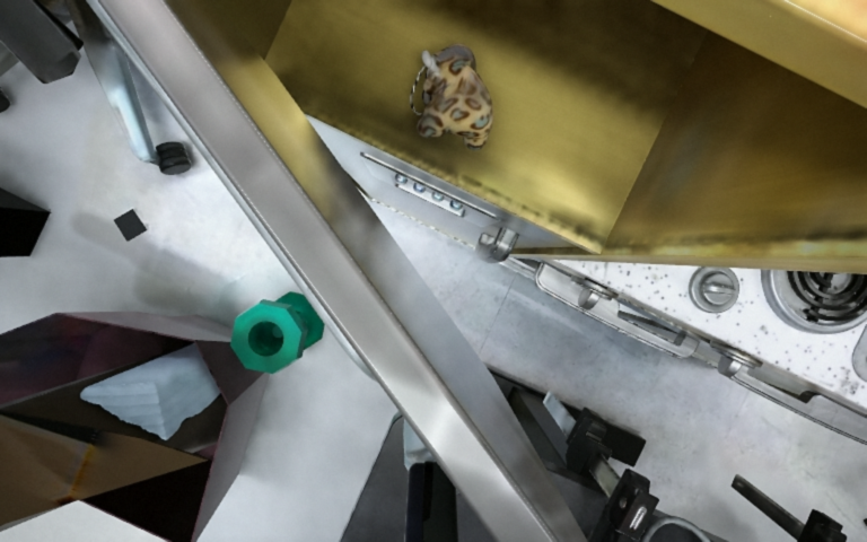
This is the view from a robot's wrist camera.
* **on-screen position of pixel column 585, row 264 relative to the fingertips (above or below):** above
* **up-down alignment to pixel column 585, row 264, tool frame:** 129 mm down
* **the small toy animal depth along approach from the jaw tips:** 214 mm
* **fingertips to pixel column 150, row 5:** 44 mm left, 99 mm up, 11 mm forward
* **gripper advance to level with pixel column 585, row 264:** 382 mm
